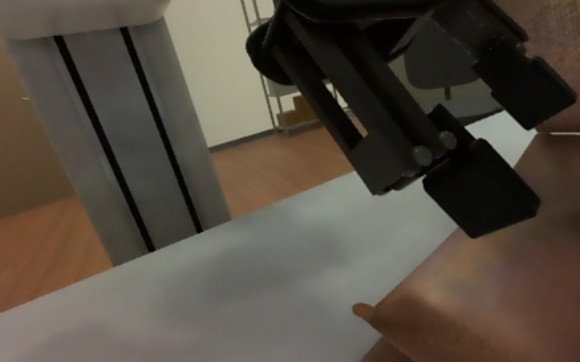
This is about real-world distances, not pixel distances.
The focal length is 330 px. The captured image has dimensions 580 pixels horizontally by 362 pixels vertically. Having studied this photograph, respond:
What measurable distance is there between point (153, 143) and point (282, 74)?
500 mm

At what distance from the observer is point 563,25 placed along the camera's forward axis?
0.140 metres

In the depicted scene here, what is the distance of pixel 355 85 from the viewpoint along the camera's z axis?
6.6 centimetres

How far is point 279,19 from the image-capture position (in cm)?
7.2

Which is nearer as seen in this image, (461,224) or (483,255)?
(461,224)

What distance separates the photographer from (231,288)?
0.861 ft

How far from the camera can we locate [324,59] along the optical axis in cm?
6.7

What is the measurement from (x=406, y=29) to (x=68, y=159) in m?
0.532

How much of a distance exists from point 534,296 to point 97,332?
0.279 metres

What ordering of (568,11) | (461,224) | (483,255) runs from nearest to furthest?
(461,224) < (568,11) < (483,255)

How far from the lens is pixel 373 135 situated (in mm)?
65

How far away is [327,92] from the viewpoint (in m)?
0.077

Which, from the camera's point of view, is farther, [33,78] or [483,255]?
[33,78]

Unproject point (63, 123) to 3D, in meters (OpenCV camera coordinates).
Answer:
(-0.298, -0.079, 0.492)

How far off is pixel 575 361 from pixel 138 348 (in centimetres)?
23.8

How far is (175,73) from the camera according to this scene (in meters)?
0.530

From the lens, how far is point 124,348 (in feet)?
0.771

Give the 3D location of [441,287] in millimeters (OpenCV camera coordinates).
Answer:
(79, 54, 163)

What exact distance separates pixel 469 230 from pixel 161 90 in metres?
0.528

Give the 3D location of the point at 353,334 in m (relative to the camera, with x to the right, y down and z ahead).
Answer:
(0.039, 0.087, 0.189)

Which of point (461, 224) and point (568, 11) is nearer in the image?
point (461, 224)

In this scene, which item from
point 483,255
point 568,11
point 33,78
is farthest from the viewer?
point 33,78

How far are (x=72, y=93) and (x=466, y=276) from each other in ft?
1.719
